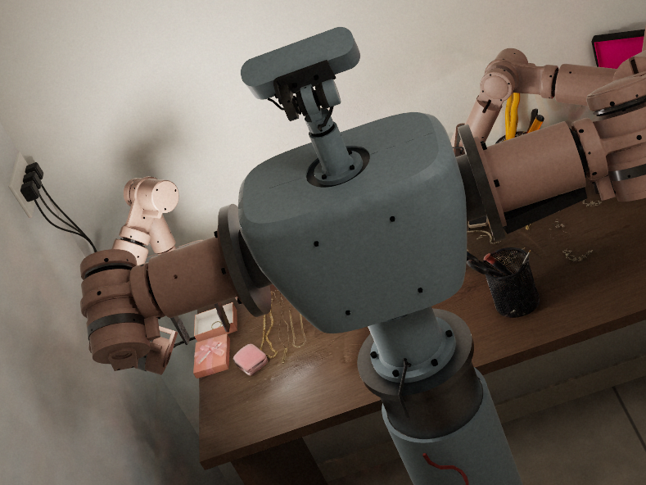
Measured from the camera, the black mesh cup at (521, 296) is 177 centimetres away.
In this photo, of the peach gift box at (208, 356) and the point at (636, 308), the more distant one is the peach gift box at (208, 356).
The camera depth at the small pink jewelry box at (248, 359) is 193 centimetres.
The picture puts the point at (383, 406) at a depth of 164 centimetres.
